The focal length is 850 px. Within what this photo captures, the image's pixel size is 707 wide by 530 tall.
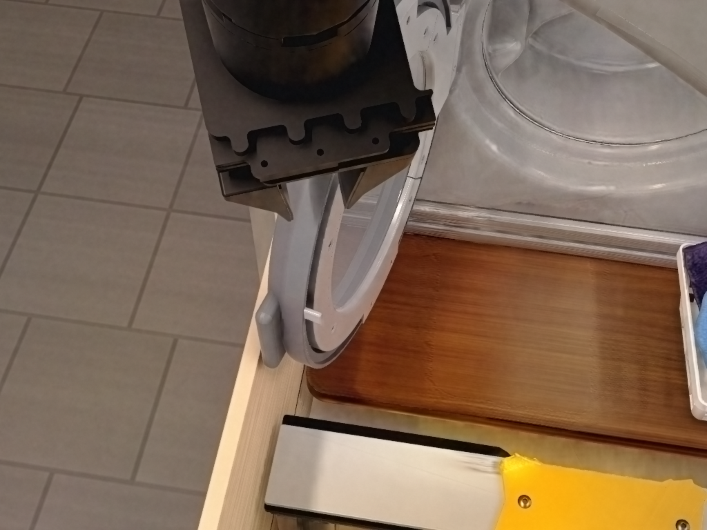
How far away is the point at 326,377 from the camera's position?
27.45 inches

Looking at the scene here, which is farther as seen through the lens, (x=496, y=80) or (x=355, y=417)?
(x=355, y=417)

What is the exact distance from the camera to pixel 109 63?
6.970ft

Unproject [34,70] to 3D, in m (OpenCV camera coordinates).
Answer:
(-0.795, -0.486, 2.108)

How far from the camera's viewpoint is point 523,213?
0.75 m

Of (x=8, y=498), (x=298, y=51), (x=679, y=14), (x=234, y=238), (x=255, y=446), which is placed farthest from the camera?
(x=234, y=238)

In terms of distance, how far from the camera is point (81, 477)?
1536 millimetres

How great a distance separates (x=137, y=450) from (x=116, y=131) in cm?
80.6

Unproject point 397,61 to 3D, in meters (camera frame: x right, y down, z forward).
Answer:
(0.015, -0.072, 0.298)

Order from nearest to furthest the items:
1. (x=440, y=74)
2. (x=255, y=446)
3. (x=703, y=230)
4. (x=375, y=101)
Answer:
1. (x=375, y=101)
2. (x=255, y=446)
3. (x=440, y=74)
4. (x=703, y=230)

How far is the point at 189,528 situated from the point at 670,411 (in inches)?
40.55

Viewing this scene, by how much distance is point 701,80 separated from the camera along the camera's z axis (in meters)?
0.13

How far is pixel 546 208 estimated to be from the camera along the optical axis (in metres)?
0.73

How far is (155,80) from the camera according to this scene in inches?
82.41

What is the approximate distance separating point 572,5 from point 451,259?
2.052ft

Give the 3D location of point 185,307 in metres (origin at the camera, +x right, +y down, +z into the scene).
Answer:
(-0.345, 0.087, 1.736)

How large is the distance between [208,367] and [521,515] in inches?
46.81

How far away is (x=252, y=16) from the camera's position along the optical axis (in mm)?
229

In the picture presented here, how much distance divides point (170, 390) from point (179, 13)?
3.577 feet

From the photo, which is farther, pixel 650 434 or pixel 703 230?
pixel 703 230

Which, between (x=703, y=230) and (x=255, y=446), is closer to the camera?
(x=255, y=446)

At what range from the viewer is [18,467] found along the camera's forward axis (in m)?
1.54

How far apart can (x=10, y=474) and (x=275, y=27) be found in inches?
59.24
